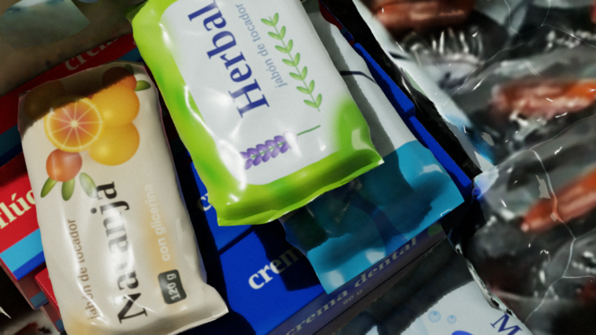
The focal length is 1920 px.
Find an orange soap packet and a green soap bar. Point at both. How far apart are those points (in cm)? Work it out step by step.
Orange soap packet: at (90, 189), depth: about 68.1 cm
Green soap bar: at (215, 86), depth: about 66.6 cm
Gap in the image plane: about 5.8 cm
Depth gap = 68.1 - 66.6 = 1.5 cm
Total distance = sqrt(gap in the image plane^2 + depth gap^2) = sqrt(5.8^2 + 1.5^2) = 6.0 cm
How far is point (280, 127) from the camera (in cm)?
65.8
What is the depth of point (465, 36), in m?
0.744
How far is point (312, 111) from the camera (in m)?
0.660
